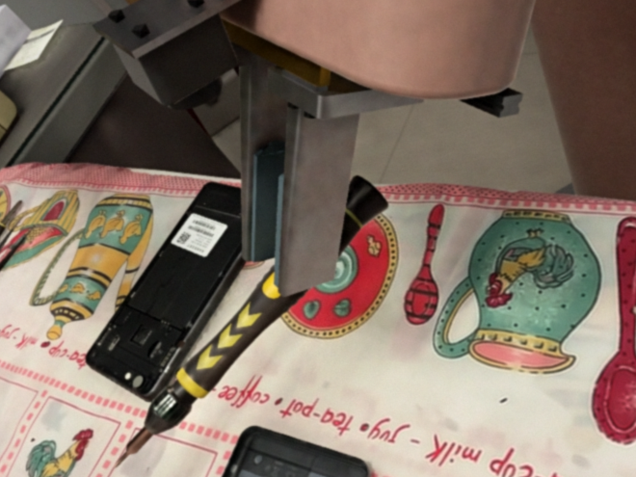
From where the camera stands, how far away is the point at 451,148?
1504mm

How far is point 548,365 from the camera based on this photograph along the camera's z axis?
0.909 ft

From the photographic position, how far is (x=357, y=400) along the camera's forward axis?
31.2cm

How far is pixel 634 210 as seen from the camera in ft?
0.981

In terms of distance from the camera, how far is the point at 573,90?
69.7 cm

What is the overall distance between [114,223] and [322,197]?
323 mm

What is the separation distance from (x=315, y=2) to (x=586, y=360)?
20.0cm

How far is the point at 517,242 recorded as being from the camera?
31.8 cm

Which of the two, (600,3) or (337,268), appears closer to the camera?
(337,268)

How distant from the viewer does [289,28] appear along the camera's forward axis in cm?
15.8

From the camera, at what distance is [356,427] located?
30.4 centimetres

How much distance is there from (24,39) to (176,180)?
0.464 meters

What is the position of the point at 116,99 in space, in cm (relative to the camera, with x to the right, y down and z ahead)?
(-22.8, -15.7, 73.5)

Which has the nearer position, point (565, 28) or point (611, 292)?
point (611, 292)

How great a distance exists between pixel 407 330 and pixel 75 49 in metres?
0.575

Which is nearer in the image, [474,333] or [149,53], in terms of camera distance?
[149,53]

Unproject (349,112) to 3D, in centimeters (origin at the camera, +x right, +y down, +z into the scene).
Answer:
(0.8, -3.3, 16.8)
